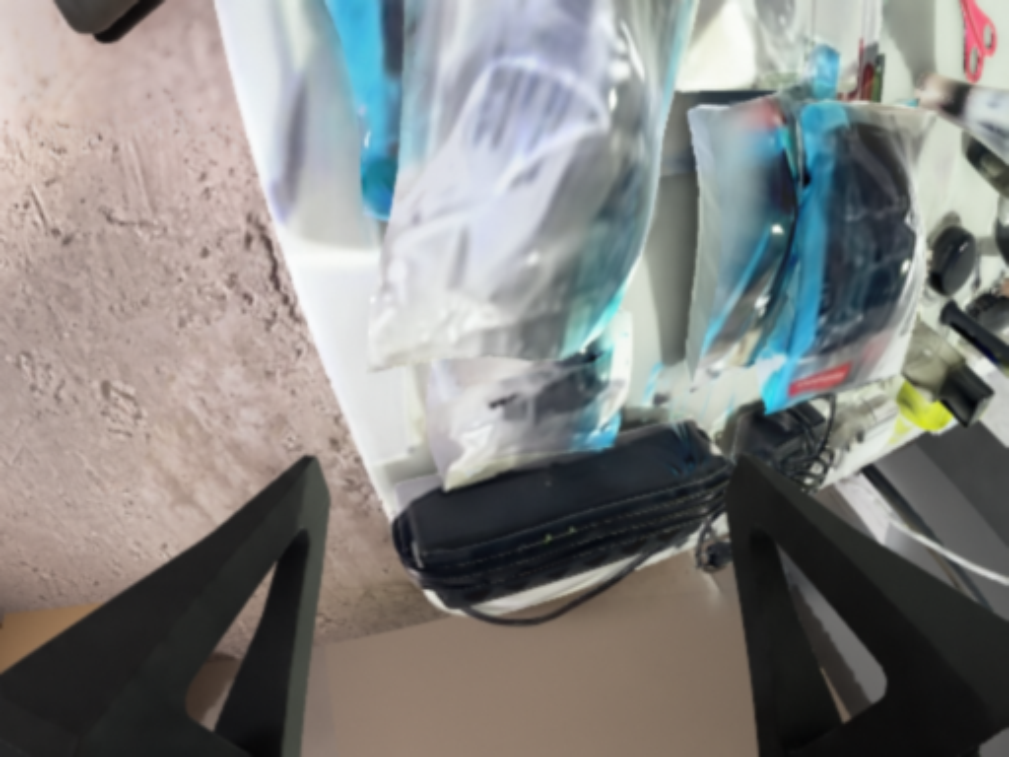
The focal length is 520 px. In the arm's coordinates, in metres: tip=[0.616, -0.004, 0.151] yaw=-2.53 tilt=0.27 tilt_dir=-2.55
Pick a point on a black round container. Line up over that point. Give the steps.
Black round container: at (950, 267)
Where the gripper would land: (461, 314)
Error right in the image ≈ 0.364 m
Error up in the image ≈ -0.023 m, after correcting for the viewing angle (in raw pixels, the point is above the landing spot)
Image right, in the arm's axes = (cos(yaw), sin(yaw)) = (cos(-2.53), sin(-2.53)) = (-0.819, -0.574)
Image up, in the arm's axes = (-sin(yaw), cos(yaw)) = (0.574, -0.819)
Move = error right × image right + error up × image up = 0.364 × (-0.819, -0.574) + (-0.023) × (0.574, -0.819) = (-0.311, -0.190) m
Target = tip + move = (0.616, -0.004) + (-0.311, -0.190) = (0.305, -0.194) m
Length of the move = √((-0.311)² + (-0.190)²) = 0.364 m
Lined up already (within 0.02 m)? 0.364 ≥ 0.02, so no
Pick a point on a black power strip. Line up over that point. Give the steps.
Black power strip: at (596, 515)
Where the gripper would land: (461, 314)
Error right in the image ≈ 0.061 m
Error up in the image ≈ -0.125 m
Image right, in the arm's axes = (cos(yaw), sin(yaw)) = (cos(-2.53), sin(-2.53)) = (-0.819, -0.574)
Image up, in the arm's axes = (-sin(yaw), cos(yaw)) = (0.574, -0.819)
Move = error right × image right + error up × image up = 0.061 × (-0.819, -0.574) + (-0.125) × (0.574, -0.819) = (-0.122, 0.067) m
Target = tip + move = (0.616, -0.004) + (-0.122, 0.067) = (0.494, 0.063) m
Length of the move = √((-0.122)² + 0.067²) = 0.139 m
Lined up already (within 0.02 m)? 0.139 ≥ 0.02, so no
